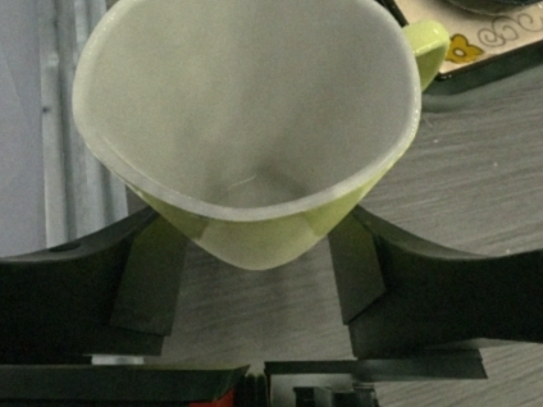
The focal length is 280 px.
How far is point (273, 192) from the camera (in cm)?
16.6
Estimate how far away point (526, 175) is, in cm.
23.8
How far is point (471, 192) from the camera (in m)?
0.226
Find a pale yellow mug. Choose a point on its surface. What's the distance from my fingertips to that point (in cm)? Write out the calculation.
Where the fingertips would meet: pixel (258, 183), depth ≈ 14.3 cm
Pale yellow mug: pixel (226, 83), depth ≈ 11.3 cm
Forward = object depth - fingertip depth = 11.3 - 14.3 = -3.0 cm
Right of the fingertips ≈ -1.2 cm
Down from the fingertips ≈ -3.9 cm
Straight-line distance = √(forward² + right² + down²) = √((-3.0)² + (-1.2)² + (-3.9)²) = 5.1 cm
